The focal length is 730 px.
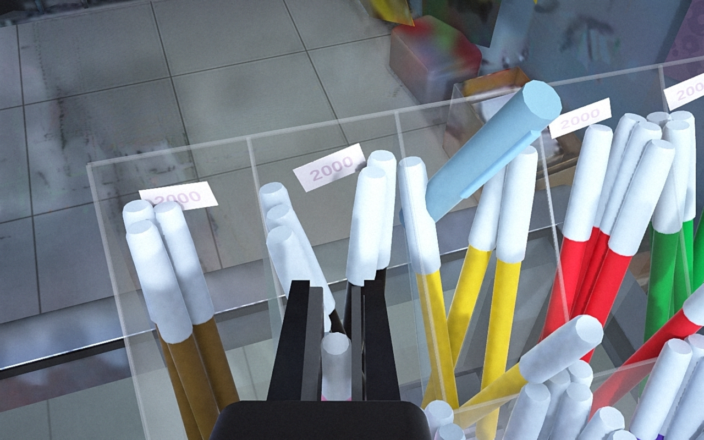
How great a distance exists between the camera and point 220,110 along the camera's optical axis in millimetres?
2017

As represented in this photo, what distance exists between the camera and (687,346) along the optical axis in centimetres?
22.9

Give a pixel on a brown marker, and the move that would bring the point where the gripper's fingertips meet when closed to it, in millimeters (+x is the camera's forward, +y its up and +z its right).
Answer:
(152, 273), offset (39, 5, -53)

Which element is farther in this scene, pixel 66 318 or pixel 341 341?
pixel 66 318

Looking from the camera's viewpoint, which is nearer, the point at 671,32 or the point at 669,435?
the point at 669,435

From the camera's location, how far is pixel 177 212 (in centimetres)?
21.0

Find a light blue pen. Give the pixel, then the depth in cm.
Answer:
(500, 131), 19.0 cm

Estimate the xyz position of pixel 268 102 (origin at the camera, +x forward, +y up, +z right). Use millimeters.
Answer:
(2043, 330, -236)

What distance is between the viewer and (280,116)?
201.1cm

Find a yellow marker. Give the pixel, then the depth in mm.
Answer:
(584,331), 181 mm

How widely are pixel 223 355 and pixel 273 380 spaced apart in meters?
0.10

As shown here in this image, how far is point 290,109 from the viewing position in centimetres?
202.8

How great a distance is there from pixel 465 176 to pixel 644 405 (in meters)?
0.10

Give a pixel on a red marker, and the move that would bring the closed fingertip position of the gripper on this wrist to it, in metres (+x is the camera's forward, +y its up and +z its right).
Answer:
(571, 229), offset (0.085, 0.017, 0.079)

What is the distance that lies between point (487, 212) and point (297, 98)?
1.86 meters

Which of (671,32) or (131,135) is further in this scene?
(131,135)

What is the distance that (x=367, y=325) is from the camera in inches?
5.94

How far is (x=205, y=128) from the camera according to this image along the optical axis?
6.472 feet

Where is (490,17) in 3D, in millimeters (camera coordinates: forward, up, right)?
(1854, 516, 354)

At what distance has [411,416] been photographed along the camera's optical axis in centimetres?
7.8

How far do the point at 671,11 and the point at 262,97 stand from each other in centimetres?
111.7
